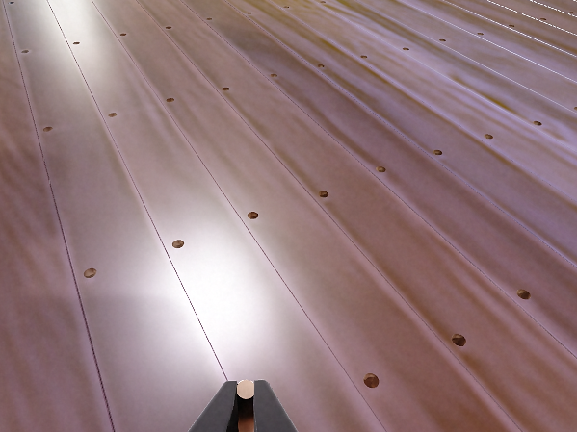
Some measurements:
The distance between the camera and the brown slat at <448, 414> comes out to 14.6 cm.
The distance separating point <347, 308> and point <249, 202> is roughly 7.5 cm.
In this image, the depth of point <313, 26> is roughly 39.4 cm.
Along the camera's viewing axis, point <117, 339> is 16.0 cm out.
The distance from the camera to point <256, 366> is 15.5 cm.
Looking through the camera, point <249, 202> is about 21.9 cm away.
